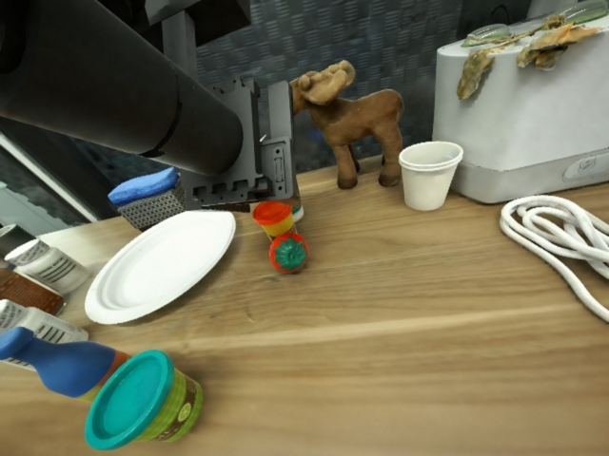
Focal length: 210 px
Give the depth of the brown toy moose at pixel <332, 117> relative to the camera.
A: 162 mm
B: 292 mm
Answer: B
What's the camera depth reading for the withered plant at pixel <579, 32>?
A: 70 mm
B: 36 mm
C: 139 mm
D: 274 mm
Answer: C
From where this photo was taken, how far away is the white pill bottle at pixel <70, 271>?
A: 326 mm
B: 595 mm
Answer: A
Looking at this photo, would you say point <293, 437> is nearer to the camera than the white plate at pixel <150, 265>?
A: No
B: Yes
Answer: B
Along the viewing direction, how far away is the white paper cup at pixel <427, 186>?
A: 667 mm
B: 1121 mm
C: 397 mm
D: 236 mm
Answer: D
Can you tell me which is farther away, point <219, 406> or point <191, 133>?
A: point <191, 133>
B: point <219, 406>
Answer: B
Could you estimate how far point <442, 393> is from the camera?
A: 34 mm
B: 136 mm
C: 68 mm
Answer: B
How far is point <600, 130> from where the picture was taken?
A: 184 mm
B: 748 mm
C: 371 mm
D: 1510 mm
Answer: A
